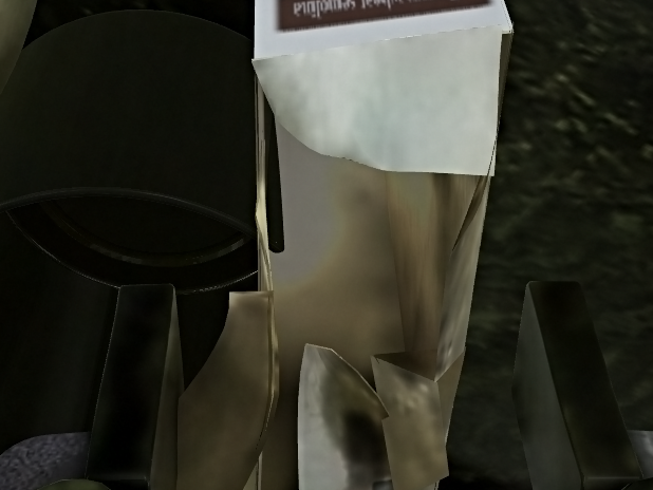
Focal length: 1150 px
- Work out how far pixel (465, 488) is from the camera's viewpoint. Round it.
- 44 cm
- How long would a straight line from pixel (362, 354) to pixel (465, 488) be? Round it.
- 23 cm
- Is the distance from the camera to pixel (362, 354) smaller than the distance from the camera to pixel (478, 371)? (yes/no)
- Yes
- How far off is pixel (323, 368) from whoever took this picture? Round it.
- 14 cm
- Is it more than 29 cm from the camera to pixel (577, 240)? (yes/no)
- Yes
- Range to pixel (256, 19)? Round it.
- 13 cm
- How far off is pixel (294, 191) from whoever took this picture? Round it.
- 26 cm
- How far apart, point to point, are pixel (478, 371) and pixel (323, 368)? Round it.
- 26 cm
